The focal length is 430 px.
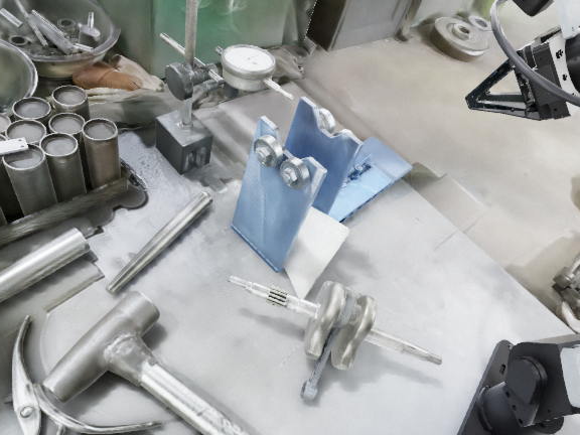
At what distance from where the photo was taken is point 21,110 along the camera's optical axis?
0.500m

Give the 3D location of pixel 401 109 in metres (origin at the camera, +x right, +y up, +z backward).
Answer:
(0.232, 0.225, -0.887)

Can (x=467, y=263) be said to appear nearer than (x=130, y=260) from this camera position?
No

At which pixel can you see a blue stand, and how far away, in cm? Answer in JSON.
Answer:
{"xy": [300, 183], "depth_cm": 42.5}

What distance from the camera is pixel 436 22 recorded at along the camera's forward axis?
3.632 feet

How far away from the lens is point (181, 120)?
0.593 meters

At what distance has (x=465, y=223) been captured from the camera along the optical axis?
72.5 cm

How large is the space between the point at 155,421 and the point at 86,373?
0.261 feet

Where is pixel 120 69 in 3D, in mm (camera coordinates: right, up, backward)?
(-270, 235, -690)

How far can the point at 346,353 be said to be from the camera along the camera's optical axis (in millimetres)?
453

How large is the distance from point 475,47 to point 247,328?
0.951m

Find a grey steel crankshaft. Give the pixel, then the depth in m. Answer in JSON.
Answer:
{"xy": [351, 319], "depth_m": 0.451}

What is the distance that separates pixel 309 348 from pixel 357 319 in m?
0.060

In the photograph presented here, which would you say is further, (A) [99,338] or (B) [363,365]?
(B) [363,365]

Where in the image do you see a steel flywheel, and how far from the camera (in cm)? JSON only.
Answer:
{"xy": [460, 40], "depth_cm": 107.6}

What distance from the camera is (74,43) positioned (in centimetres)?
69.2

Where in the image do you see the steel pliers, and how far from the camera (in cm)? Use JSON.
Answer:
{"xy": [31, 420], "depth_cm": 38.5}

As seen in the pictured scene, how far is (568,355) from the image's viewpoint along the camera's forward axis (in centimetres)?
38.2

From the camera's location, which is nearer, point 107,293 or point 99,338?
point 99,338

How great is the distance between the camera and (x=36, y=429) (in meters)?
0.384

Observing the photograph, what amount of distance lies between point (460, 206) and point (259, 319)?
434 mm

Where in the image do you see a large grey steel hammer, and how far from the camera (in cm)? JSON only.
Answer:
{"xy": [137, 312], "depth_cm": 43.5}
